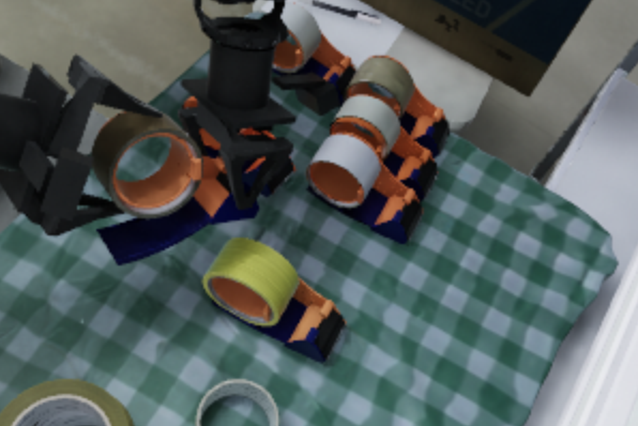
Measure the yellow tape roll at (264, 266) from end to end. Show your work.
True size ~ 9.1 cm
Endpoints: (216, 259), (288, 302)
Apparent size = sqrt((288 - 216)**2 + (302 - 259)**2) = 84 px
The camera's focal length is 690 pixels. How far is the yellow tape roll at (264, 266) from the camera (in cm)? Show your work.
Distance from the camera = focal length * true size / apparent size = 690 * 9.1 / 84 = 74.8 cm
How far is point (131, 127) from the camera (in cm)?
58.1
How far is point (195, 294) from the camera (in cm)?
79.3
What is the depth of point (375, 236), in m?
0.881
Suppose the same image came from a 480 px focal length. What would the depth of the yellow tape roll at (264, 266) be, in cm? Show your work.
Distance from the camera = focal length * true size / apparent size = 480 * 9.1 / 84 = 52.0 cm
